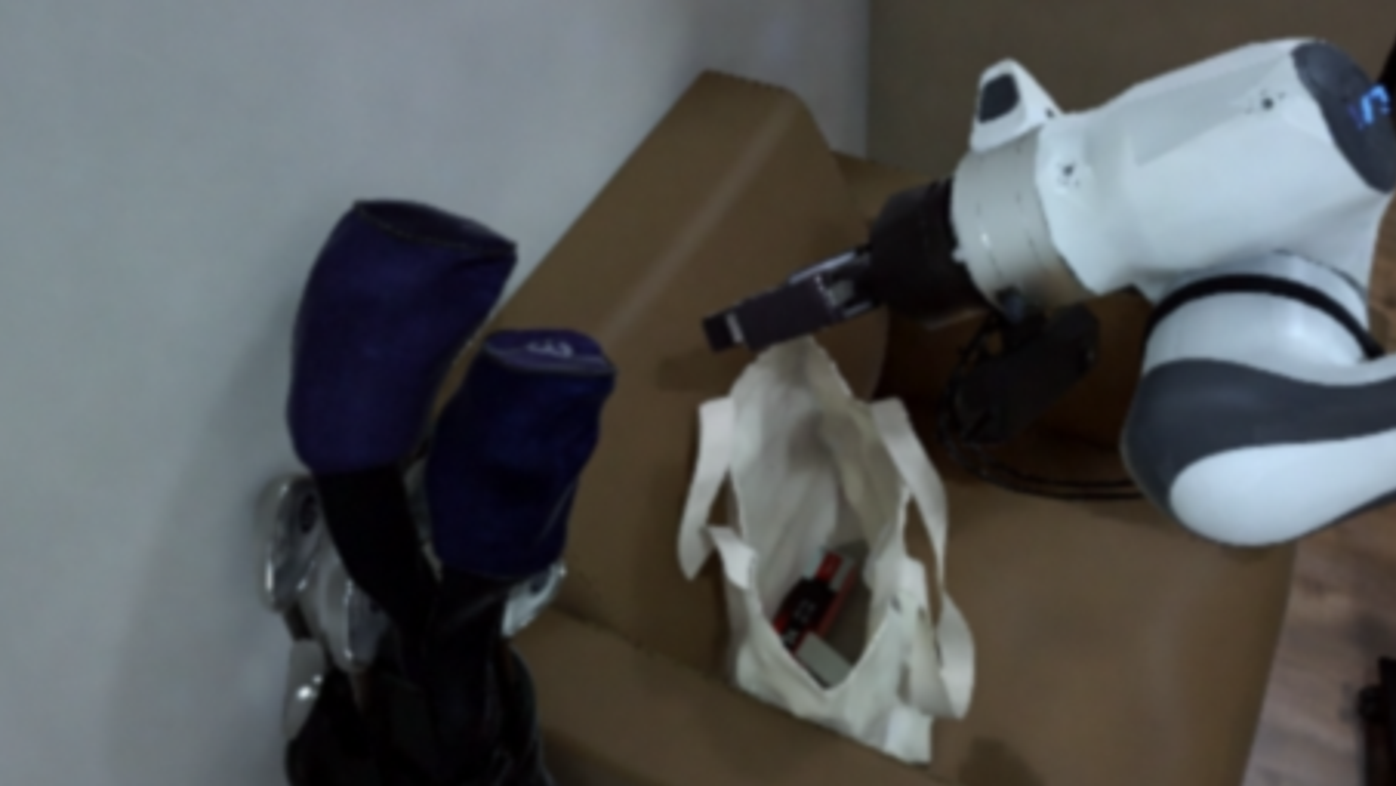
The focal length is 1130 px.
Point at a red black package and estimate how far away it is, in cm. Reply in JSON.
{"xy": [827, 577], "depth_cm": 120.9}
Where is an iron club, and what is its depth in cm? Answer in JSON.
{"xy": [355, 633], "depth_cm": 76.2}
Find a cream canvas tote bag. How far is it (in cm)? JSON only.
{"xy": [879, 698], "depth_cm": 95.2}
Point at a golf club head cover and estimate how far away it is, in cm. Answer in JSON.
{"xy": [488, 448], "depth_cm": 66.1}
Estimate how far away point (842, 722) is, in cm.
88.4
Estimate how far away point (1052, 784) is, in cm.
108.5
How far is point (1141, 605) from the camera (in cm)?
118.8
